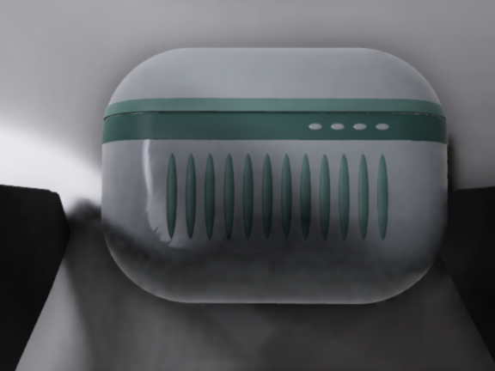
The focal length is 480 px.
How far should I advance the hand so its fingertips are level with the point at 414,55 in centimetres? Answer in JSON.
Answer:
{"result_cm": 2.1}
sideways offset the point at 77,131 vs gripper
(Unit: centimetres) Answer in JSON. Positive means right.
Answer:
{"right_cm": -3.5}
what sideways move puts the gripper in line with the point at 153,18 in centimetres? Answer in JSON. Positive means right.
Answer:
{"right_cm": -2.0}
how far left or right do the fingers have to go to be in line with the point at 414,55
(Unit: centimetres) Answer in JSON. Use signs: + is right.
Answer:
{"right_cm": 3.3}
